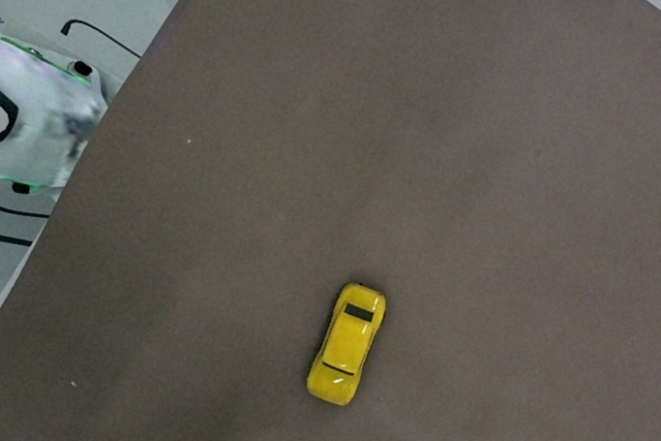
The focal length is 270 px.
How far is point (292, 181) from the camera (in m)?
0.26
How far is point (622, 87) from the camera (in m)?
0.25
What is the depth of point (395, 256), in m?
0.26
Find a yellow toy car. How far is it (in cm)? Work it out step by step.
Location: (325, 377)
Opposite edges: (325, 400), (367, 288)
Apparent size = √((367 - 325)² + (400 - 288)²) = 120 px
Real size ≈ 10.6 cm
Distance = focal length · real size / apparent size = 270 · 10.6 / 120 = 23.9 cm
